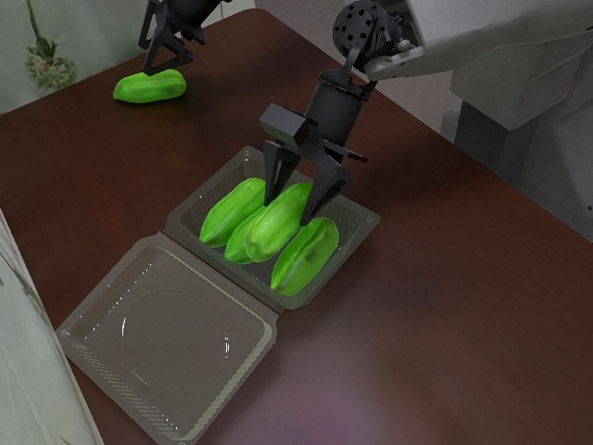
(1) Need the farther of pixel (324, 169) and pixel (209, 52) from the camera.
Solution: Pixel (209, 52) is farther.
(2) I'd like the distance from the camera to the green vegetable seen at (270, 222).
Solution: Around 58.5 centimetres.
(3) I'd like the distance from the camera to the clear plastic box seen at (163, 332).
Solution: Around 59.8 centimetres.
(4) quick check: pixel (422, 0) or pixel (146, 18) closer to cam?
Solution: pixel (422, 0)
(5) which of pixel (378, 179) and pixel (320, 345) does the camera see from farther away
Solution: Pixel (378, 179).
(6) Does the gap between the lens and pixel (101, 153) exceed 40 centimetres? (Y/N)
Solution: Y
